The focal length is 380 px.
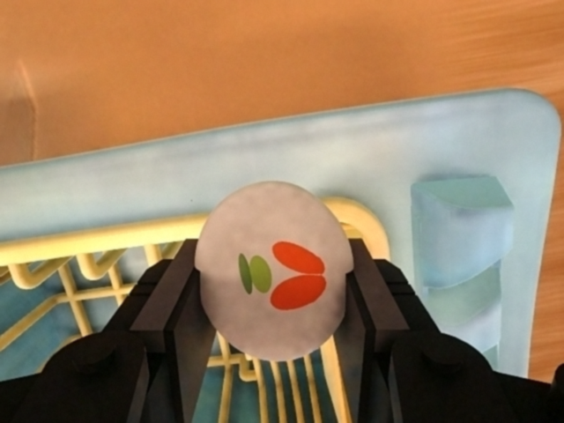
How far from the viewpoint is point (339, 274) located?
0.235ft

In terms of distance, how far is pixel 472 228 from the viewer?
4.69 inches

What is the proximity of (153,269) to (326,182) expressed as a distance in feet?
0.23

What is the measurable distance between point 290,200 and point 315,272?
0.048 feet

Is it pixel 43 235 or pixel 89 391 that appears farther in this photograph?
pixel 43 235

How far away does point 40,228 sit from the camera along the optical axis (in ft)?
0.46

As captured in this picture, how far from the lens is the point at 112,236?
0.13 meters

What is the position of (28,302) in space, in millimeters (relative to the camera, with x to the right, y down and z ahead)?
(-133, 48, 200)

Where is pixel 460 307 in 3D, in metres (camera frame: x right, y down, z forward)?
(0.062, 0.033, 0.133)

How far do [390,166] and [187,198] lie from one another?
0.238 ft

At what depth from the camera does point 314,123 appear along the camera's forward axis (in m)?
0.13

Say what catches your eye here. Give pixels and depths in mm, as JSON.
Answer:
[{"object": "yellow dish rack", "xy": [49, 248], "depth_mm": 133}]

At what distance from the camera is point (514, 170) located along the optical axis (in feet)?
0.43

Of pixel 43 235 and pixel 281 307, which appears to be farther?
pixel 43 235

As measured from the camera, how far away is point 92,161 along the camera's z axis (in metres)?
0.13

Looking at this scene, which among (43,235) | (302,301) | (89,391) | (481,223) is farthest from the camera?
(43,235)

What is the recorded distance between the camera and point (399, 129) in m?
0.13

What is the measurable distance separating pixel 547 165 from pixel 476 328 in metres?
0.06
